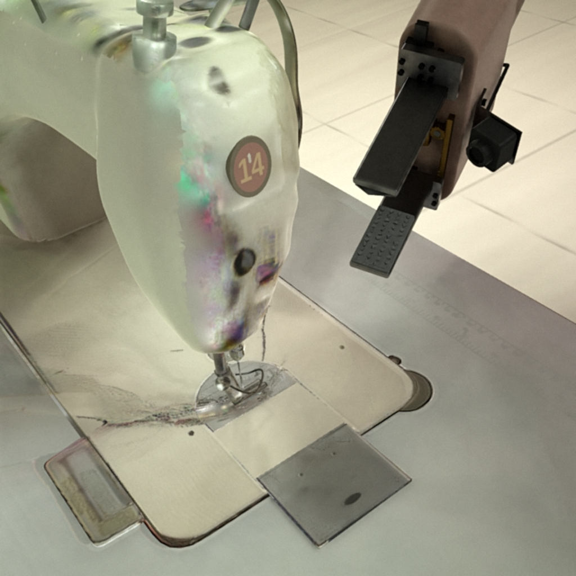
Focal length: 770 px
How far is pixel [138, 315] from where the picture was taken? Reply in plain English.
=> The image puts pixel [138, 315] at a depth of 55.5 cm.
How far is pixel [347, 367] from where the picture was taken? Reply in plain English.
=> The image puts pixel [347, 367] at a depth of 49.3 cm.
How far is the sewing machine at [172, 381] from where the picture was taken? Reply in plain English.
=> The image puts the sewing machine at [172, 381] at a depth of 49.7 cm.
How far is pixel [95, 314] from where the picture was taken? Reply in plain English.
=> The image puts pixel [95, 314] at a depth of 56.0 cm.
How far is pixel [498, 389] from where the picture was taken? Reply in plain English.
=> The image puts pixel [498, 389] at a depth of 46.7 cm.
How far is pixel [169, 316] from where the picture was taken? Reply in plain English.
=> The image puts pixel [169, 316] at a depth of 39.2 cm.
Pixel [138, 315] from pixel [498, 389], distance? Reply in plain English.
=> Pixel [138, 315] and pixel [498, 389] sit about 25.4 cm from each other.
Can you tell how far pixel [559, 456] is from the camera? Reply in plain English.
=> The estimated depth of pixel [559, 456] from the camera is 42.4 cm.
